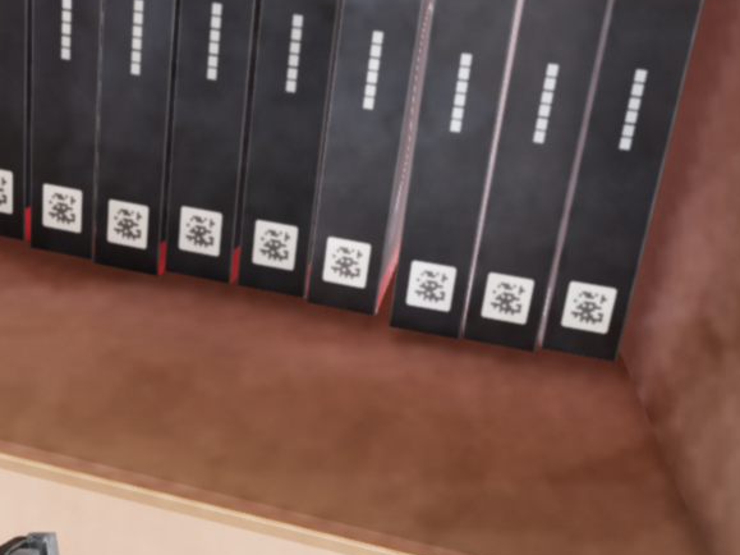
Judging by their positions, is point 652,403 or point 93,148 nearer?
point 652,403

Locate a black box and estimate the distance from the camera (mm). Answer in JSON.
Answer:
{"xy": [59, 54], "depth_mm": 249}

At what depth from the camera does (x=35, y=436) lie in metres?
0.177

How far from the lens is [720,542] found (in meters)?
0.169

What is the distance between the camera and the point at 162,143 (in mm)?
254

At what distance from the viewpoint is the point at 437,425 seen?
0.211 metres

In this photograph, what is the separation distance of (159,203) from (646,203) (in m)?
0.180

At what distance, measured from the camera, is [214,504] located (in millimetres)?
164

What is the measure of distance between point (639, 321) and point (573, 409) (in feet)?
0.176

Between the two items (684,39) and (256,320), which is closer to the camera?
(684,39)

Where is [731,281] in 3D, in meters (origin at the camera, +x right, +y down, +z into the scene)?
(0.098, 0.001, 0.184)

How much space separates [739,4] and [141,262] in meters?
0.234

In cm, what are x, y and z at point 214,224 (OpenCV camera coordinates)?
(-6.0, -2.1, 26.2)

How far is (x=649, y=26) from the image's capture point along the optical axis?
213mm

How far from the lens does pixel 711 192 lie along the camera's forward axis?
209mm

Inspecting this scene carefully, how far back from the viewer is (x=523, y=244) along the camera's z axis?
24.4cm

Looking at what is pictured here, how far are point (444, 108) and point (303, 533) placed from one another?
143mm
